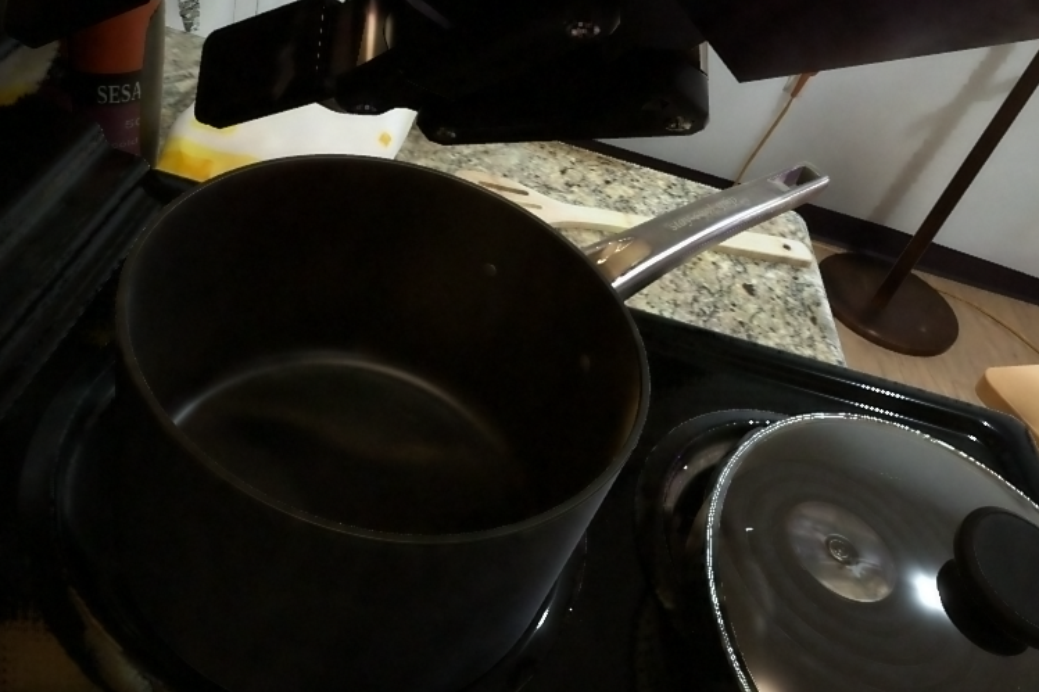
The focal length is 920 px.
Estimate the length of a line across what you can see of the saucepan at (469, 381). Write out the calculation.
True size ~ 18.5 cm
Endpoints: (465, 686), (473, 183)
Apparent size = sqrt((473 - 465)**2 + (686 - 183)**2) = 503 px
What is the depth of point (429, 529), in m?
0.37
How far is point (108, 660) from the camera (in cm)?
31.1
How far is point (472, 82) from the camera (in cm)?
15.8
